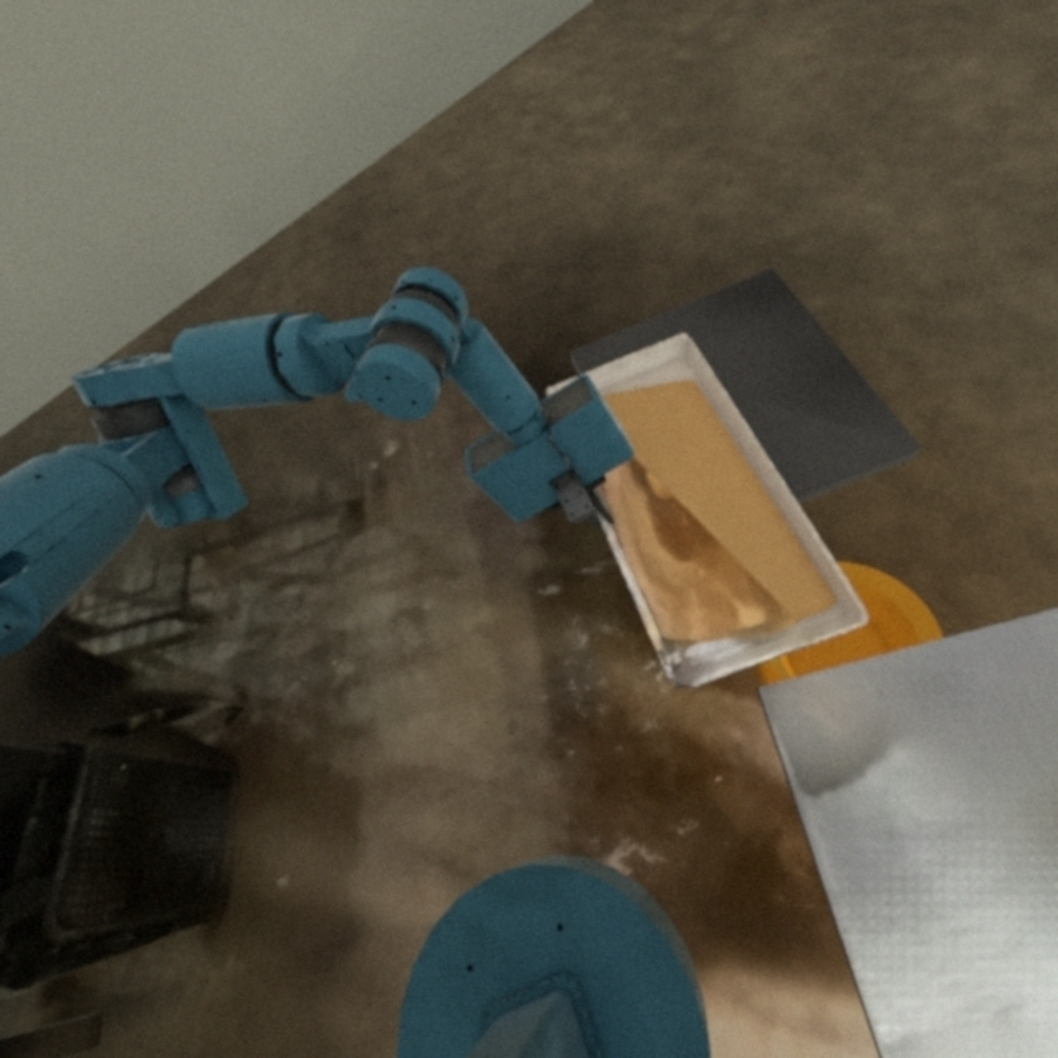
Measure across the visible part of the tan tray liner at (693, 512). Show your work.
Real size ≈ 16.7 cm
Endpoints: (622, 545), (760, 482)
Size in pixels = √((760 − 622)² + (545 − 482)²) = 152 px
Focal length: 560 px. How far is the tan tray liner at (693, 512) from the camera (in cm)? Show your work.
Distance from the camera = focal length × real size ÷ size in pixels = 560 × 16.7 ÷ 152 = 61.5 cm
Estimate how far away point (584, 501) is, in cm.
54.8
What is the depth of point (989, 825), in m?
0.483
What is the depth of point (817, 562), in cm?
57.2
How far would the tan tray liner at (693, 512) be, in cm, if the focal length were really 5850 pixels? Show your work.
Distance from the camera = focal length × real size ÷ size in pixels = 5850 × 16.7 ÷ 152 = 642.7 cm
